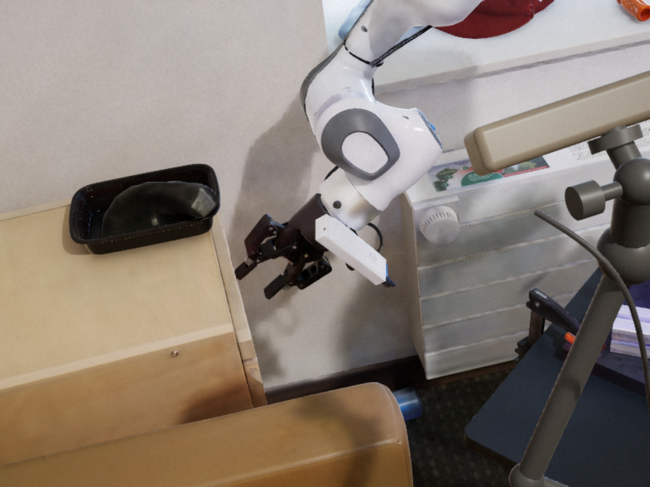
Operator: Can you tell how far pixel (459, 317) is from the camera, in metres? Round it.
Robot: 1.8
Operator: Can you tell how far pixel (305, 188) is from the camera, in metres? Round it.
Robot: 1.7
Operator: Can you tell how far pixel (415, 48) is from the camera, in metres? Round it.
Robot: 1.6
